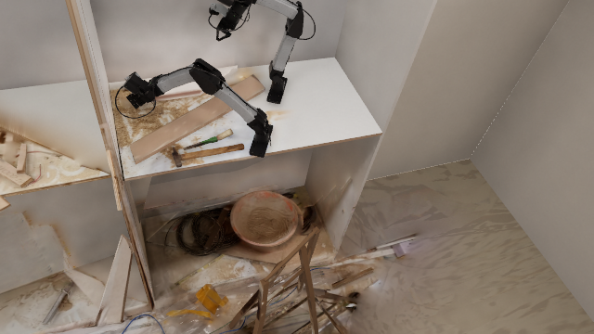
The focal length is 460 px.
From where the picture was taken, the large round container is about 3.2 metres away.
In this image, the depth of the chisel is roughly 2.0 metres.
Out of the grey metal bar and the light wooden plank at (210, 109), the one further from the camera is the grey metal bar.
